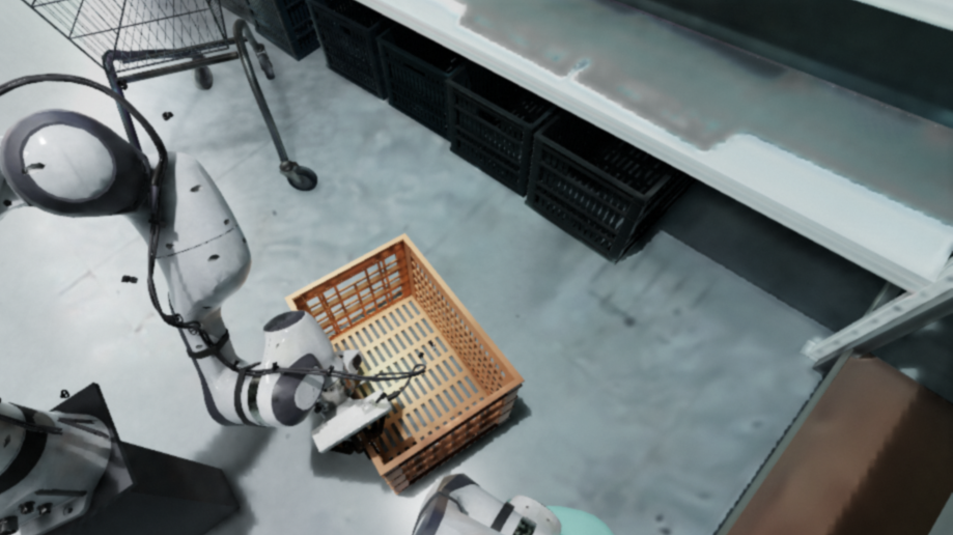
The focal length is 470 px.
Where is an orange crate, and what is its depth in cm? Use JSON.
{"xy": [456, 443], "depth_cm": 107.7}
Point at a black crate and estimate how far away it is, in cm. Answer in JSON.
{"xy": [556, 171], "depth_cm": 128.4}
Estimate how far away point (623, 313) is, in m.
1.29
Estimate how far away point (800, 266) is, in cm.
130.0
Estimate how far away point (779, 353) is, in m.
1.20
